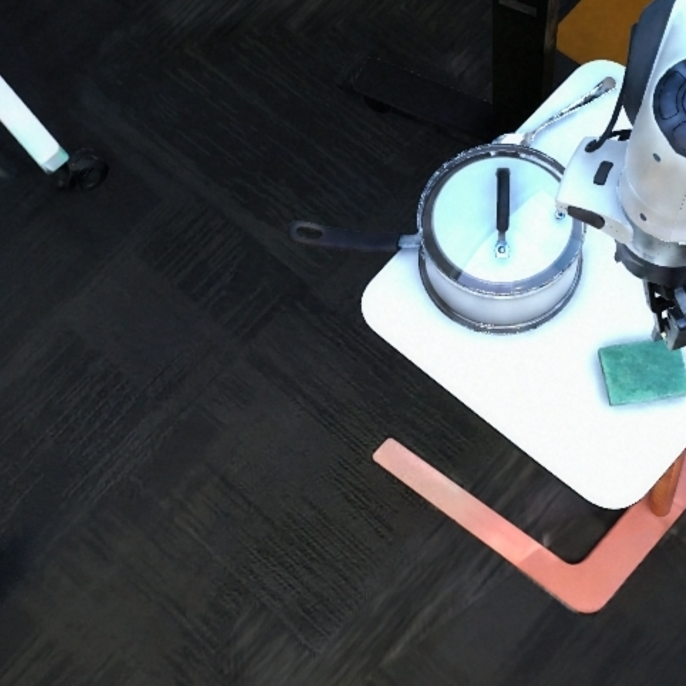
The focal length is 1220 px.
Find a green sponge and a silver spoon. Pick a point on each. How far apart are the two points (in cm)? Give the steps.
Green sponge: at (636, 382), depth: about 121.3 cm
Silver spoon: at (612, 84), depth: about 136.4 cm
Gap across the image: about 32.1 cm
Depth gap = 136.4 - 121.3 = 15.1 cm
Straight-line distance = sqrt(gap across the image^2 + depth gap^2) = sqrt(32.1^2 + 15.1^2) = 35.5 cm
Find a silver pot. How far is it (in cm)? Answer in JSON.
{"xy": [530, 313], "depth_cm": 124.2}
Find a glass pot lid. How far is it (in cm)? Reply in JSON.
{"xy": [515, 219], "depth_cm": 118.8}
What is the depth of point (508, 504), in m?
1.817
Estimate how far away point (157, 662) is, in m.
1.778
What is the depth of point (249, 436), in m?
1.899
